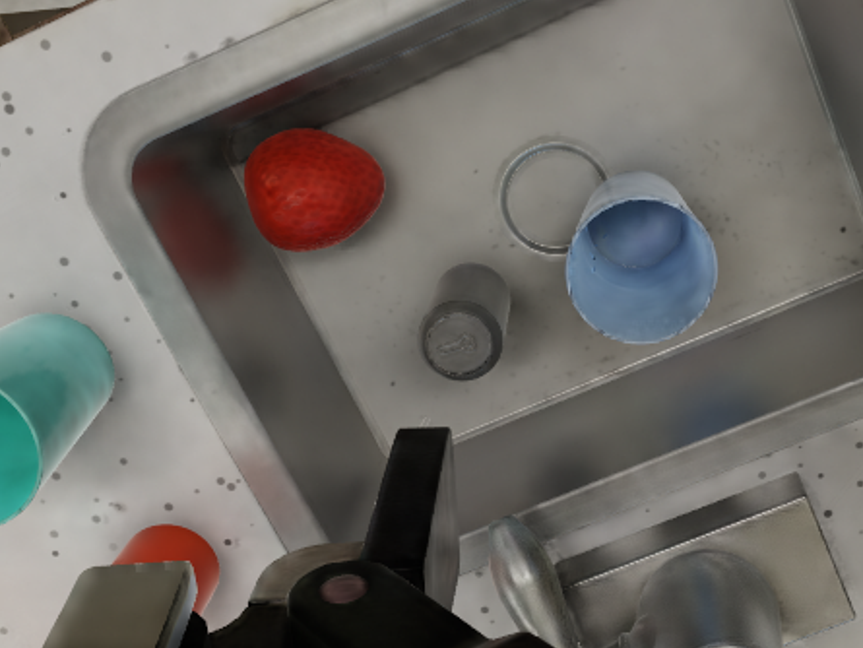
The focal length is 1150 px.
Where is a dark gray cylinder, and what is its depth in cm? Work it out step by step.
Location: (450, 352)
Edge pixels: (427, 312), (506, 331)
Size in pixels = sqrt((506 - 427)^2 + (331 - 312)^2) = 81 px
True size: about 2.8 cm
Depth = focal length * true size / size in pixels = 1150 * 2.8 / 81 = 39.8 cm
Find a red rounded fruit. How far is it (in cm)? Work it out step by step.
Location: (297, 173)
Edge pixels: (250, 207), (377, 164)
Size in pixels = sqrt((377 - 250)^2 + (207 - 164)^2) = 134 px
True size: about 4.5 cm
Depth = focal length * true size / size in pixels = 1150 * 4.5 / 134 = 38.6 cm
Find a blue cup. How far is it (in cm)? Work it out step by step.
Location: (635, 293)
Edge pixels: (589, 200), (686, 329)
Size in pixels = sqrt((686 - 589)^2 + (329 - 200)^2) = 161 px
True size: about 5.3 cm
Depth = focal length * true size / size in pixels = 1150 * 5.3 / 161 = 37.9 cm
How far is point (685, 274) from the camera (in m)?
0.396
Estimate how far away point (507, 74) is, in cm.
40.5
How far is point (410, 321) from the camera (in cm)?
43.5
